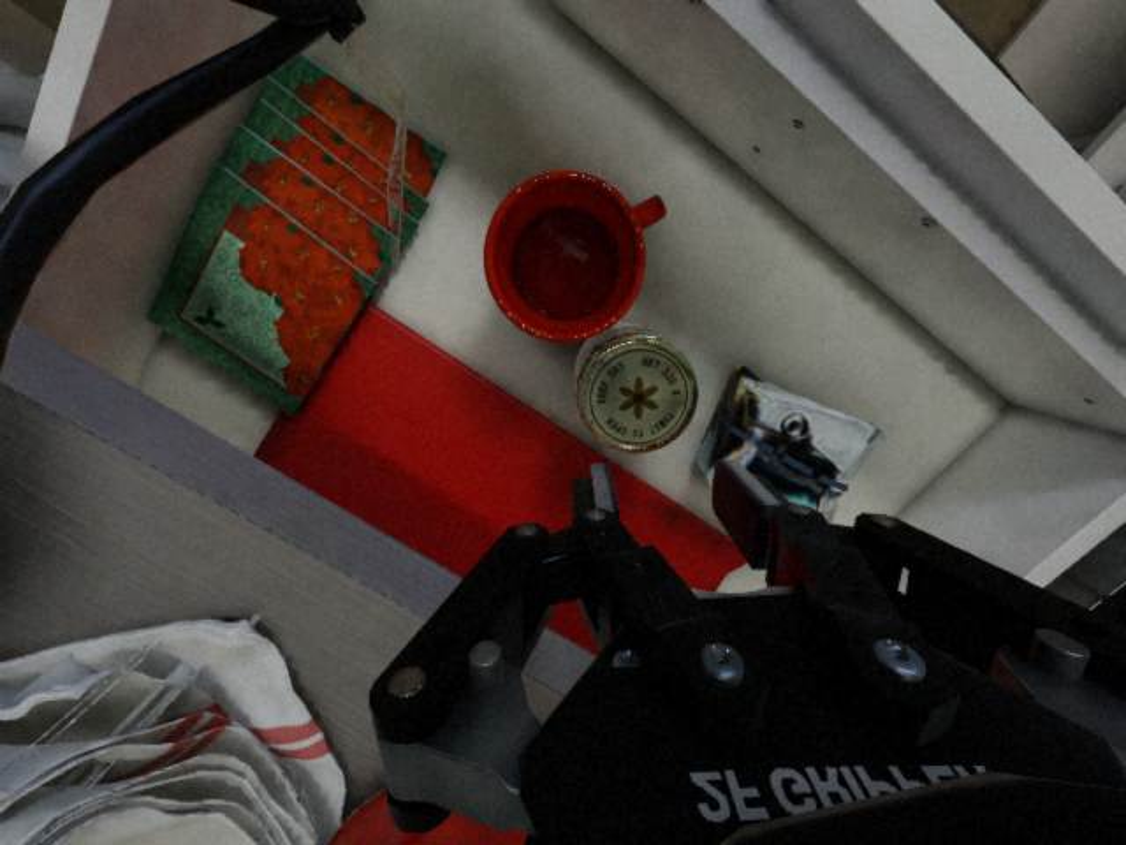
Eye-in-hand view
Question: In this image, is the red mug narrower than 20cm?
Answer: Yep

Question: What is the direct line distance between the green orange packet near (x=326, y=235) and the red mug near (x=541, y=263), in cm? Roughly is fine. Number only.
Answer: 15

